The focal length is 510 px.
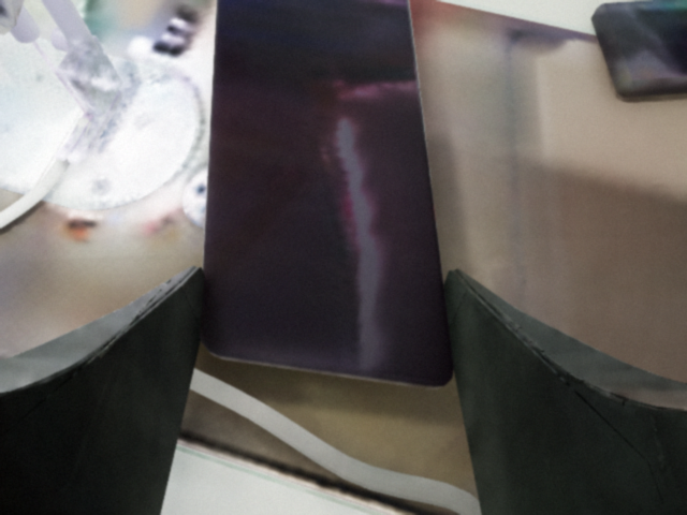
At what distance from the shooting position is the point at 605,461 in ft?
0.220

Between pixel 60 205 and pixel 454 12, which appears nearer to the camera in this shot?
pixel 60 205

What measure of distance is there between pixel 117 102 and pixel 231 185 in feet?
0.178

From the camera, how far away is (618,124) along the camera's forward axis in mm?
177

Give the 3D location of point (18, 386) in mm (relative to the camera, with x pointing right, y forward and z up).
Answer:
(-42, 66, -17)

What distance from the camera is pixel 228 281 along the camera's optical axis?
0.479ft

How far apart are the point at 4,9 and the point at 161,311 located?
0.202 feet

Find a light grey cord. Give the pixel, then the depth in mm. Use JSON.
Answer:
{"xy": [208, 387], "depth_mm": 140}

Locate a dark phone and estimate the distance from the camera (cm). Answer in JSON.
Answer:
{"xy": [340, 268], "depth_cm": 14.8}

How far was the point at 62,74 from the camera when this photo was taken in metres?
0.153

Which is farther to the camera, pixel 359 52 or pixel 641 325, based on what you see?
pixel 359 52

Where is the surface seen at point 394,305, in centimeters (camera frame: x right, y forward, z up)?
(1.4, 14.4, -1.3)

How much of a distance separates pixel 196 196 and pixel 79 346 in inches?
3.41

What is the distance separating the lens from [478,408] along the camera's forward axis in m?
0.119

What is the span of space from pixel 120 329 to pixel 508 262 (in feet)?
0.369

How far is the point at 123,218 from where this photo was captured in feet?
0.538

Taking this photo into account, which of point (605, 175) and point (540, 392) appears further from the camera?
point (605, 175)

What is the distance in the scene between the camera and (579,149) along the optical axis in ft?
0.569

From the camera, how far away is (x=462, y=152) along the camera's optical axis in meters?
0.173
